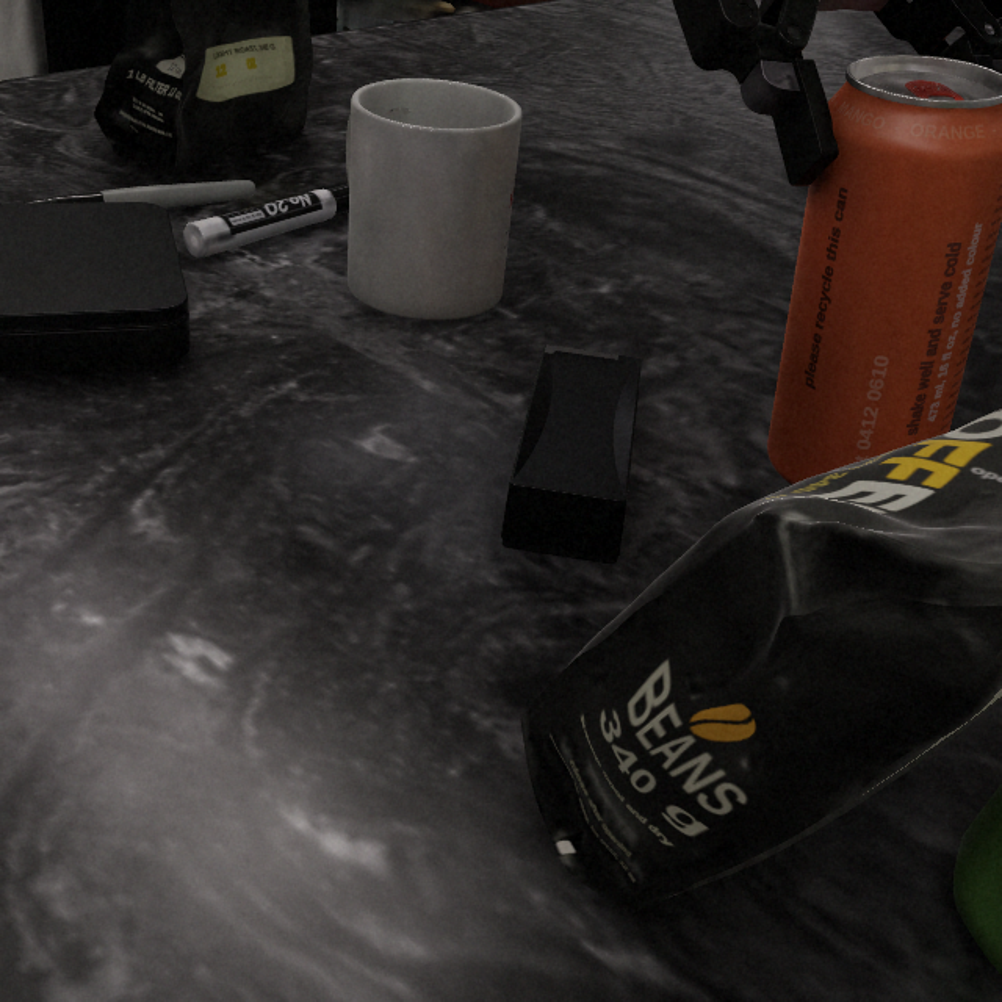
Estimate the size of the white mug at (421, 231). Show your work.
Physical span ≈ 12.4 cm
Edge pixels: (412, 319), (439, 79)
Span in the image = √((439 - 412)² + (319 - 79)²) = 242 px
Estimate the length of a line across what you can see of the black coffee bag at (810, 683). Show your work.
Physical span ≈ 6.9 cm
Edge pixels: (714, 524), (876, 793)
Span in the image = √((876 - 714)² + (793 - 524)²) = 314 px
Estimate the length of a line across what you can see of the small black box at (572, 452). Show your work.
Physical span ≈ 4.3 cm
Edge pixels: (518, 445), (630, 461)
Span in the image = √((630 - 518)² + (461 - 445)²) = 113 px
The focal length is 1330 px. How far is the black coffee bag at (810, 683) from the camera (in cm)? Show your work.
Distance = focal length · physical span / span in the image = 1330 · 6.9 / 314 = 29.2 cm
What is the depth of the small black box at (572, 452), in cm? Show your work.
Distance = focal length · physical span / span in the image = 1330 · 4.3 / 113 = 50.6 cm
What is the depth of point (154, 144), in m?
0.791
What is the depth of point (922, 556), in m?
0.247
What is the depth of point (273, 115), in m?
0.850
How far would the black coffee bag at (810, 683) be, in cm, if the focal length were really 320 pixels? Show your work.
Distance = focal length · physical span / span in the image = 320 · 6.9 / 314 = 7.0 cm
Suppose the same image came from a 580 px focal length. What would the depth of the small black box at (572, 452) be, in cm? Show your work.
Distance = focal length · physical span / span in the image = 580 · 4.3 / 113 = 22.1 cm
